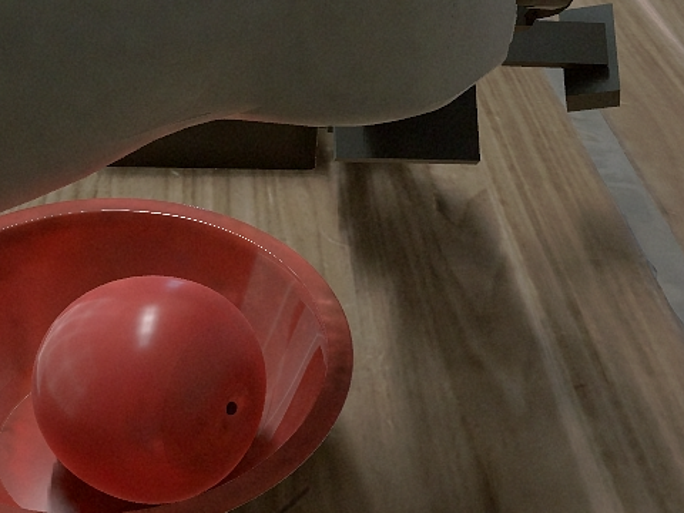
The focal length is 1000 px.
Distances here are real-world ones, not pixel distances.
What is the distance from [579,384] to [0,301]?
0.235 meters

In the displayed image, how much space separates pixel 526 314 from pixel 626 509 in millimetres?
110

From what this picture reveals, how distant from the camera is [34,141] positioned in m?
0.148

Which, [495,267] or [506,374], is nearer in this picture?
[506,374]

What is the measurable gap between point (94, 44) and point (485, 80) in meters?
0.516

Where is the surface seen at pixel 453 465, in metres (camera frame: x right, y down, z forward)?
(0.042, 0.078, 0.377)

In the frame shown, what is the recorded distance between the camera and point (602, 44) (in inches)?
17.86

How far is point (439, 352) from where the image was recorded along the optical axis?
427mm

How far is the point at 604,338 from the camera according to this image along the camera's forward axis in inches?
17.58

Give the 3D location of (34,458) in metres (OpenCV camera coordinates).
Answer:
(-0.109, 0.072, 0.353)

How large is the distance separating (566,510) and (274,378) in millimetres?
116

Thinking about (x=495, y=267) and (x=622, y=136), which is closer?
(x=495, y=267)

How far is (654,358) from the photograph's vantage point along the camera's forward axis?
0.439m

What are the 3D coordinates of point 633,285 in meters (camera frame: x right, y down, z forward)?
(0.138, 0.014, 0.480)

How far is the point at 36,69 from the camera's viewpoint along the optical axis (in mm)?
138

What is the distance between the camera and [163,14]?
15.7cm

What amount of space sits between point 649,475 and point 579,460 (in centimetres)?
2.6

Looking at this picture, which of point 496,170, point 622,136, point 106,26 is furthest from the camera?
point 622,136

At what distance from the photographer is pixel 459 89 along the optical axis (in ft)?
0.855

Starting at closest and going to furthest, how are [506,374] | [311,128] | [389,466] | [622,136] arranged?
[389,466], [506,374], [311,128], [622,136]

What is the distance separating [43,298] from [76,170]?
0.232 m

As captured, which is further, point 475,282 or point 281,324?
point 475,282

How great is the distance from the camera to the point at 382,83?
22.7cm
